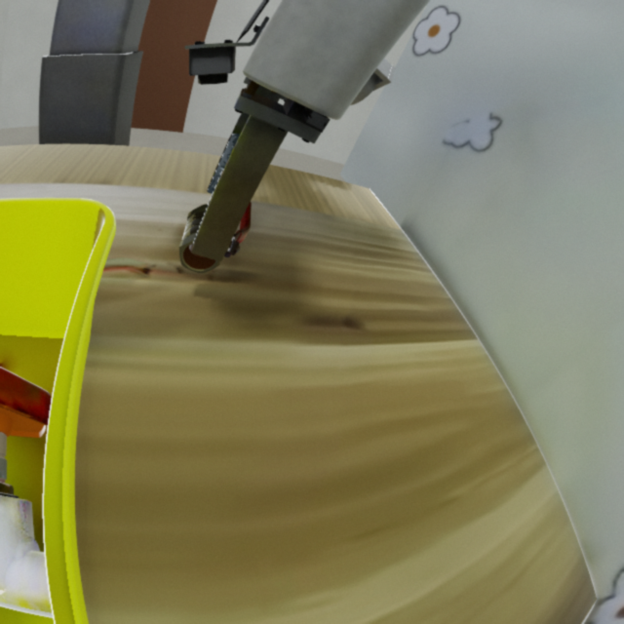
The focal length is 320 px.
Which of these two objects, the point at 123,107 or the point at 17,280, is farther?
the point at 123,107

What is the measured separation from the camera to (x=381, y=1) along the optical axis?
0.227 feet

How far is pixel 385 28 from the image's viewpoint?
0.078 meters

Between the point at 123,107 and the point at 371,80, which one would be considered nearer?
the point at 371,80

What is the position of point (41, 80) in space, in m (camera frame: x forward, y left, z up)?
(0.253, 0.390, 0.334)

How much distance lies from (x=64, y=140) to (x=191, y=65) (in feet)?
1.321

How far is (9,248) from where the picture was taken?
0.353ft

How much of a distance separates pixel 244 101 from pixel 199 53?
63 millimetres

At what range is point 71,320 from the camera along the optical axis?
0.078 meters

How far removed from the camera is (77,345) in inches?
2.96

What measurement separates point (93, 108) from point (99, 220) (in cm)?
39.4

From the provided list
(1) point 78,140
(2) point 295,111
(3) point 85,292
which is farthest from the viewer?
(1) point 78,140

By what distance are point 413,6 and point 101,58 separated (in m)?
0.449

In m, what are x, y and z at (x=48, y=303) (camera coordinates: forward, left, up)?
(0.131, 0.142, 0.004)

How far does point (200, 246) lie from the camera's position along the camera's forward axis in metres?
0.174

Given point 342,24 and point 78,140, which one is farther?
point 78,140

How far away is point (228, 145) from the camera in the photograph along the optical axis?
0.678 ft

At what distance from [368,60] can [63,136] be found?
1.638 feet

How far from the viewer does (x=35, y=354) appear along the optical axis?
0.132 meters

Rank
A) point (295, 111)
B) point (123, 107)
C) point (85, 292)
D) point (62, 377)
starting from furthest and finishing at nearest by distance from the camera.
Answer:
point (123, 107), point (295, 111), point (85, 292), point (62, 377)

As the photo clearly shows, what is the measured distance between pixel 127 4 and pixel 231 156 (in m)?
0.406

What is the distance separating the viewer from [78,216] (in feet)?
0.388

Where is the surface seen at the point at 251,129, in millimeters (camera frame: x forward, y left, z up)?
(129, 28, 84)
